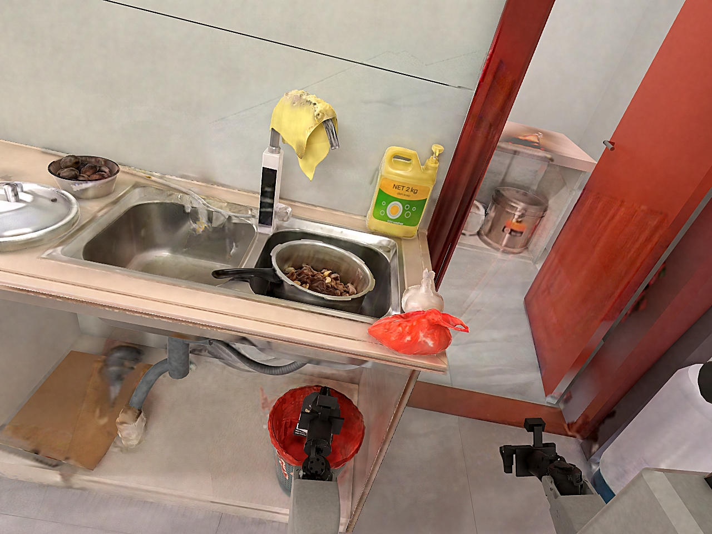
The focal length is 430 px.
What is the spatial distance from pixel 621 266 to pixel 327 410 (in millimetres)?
1309

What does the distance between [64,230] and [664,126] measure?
1.975 meters

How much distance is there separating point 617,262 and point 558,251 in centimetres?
61.6

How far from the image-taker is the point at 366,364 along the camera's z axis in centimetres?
87.8

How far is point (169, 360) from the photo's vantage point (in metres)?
1.221

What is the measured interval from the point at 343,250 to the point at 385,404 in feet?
1.381

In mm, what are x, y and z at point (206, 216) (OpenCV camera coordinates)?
(-412, -141, 1175)

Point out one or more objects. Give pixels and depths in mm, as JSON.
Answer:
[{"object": "sink tap", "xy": [270, 188], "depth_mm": 1054}, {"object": "yellow cloth", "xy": [302, 111], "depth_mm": 896}, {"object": "yellow jug", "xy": [399, 218], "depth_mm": 1170}, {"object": "red plastic bag", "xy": [400, 331], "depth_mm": 792}]

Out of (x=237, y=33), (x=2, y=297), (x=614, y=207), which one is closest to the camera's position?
(x=2, y=297)

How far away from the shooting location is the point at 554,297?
214.1 cm

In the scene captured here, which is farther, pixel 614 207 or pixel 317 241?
pixel 614 207

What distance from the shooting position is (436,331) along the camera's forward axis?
2.668 feet

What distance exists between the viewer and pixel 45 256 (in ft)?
2.749

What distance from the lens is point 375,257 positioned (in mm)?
1197

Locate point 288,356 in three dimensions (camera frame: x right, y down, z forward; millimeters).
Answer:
(-155, 207, 986)

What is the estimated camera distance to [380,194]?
1.141 meters

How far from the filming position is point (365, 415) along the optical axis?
1.357 meters

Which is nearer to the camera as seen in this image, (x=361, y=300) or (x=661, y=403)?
(x=361, y=300)
